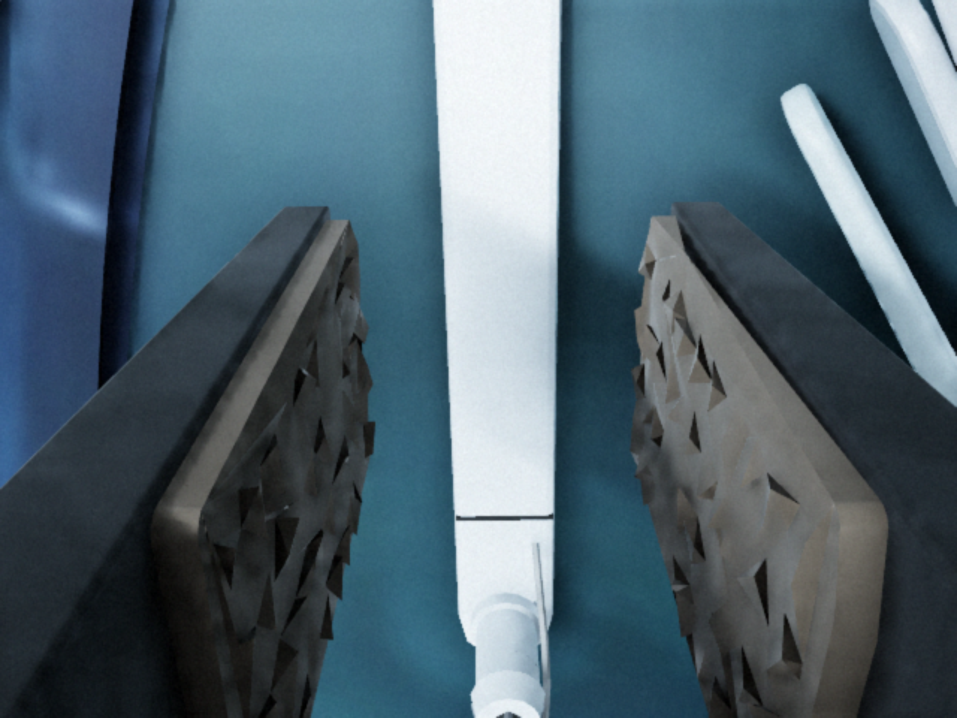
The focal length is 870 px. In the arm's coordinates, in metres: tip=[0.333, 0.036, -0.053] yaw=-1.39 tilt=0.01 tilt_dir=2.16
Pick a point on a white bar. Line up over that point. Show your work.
White bar: at (518, 118)
Spot straight below the gripper: (499, 262)
Offset right in the picture ~ 0.002 m
Offset up in the picture ~ 0.017 m
Picture right, in the arm's axes = (cos(yaw), sin(yaw)) = (cos(-1.39), sin(-1.39)) = (0.180, -0.984)
Picture up, in the arm's axes = (-sin(yaw), cos(yaw)) = (0.984, 0.180)
Move = offset right * picture right + offset up * picture up = 0.002 * (0.180, -0.984) + 0.017 * (0.984, 0.180) = (0.017, 0.001) m
Goal = tip + move = (0.333, 0.036) + (0.017, 0.001) = (0.350, 0.037) m
Distance to move = sqrt(0.017**2 + 0.001**2) = 0.017 m
Lined up to begin with (within 0.02 m)? 0.017 < 0.02, so yes
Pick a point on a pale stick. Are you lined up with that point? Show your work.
Pale stick: at (829, 174)
Spot straight below the gripper: (499, 262)
Offset right in the picture ~ 0.033 m
Offset up in the picture ~ 0.012 m
Picture right, in the arm's axes = (cos(yaw), sin(yaw)) = (cos(-1.39), sin(-1.39)) = (0.180, -0.984)
Picture up, in the arm's axes = (-sin(yaw), cos(yaw)) = (0.984, 0.180)
Move = offset right * picture right + offset up * picture up = 0.033 * (0.180, -0.984) + 0.012 * (0.984, 0.180) = (0.018, -0.030) m
Goal = tip + move = (0.333, 0.036) + (0.018, -0.030) = (0.351, 0.006) m
Distance to move = sqrt(0.018**2 + (-0.030)**2) = 0.035 m
Lined up (within 0.02 m)? 0.035 >= 0.02, so no
